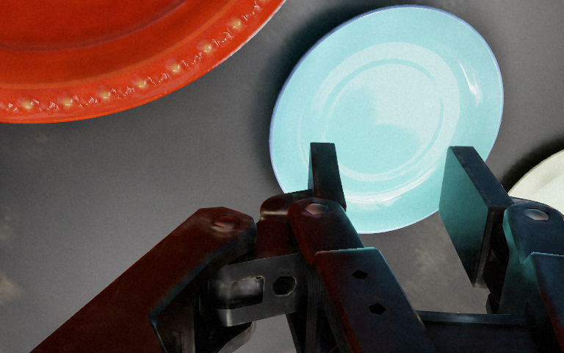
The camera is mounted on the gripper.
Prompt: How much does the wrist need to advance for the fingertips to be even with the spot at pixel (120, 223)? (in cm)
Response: Looks like 6.3 cm.

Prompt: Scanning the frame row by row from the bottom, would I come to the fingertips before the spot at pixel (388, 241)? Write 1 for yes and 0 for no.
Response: 0.

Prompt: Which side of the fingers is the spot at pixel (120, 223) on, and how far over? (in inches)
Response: About 3.8 in left.

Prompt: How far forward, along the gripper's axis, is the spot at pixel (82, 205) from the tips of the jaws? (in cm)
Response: 5.9 cm or so.

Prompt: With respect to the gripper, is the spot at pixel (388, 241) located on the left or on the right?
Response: Confirmed: right.

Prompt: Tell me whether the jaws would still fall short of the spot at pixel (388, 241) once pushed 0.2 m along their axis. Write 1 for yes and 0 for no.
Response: 0

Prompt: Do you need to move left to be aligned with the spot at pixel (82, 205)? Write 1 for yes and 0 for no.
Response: 1

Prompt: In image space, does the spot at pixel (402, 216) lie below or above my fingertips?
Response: The spot at pixel (402, 216) appears below the fingertips in the image.

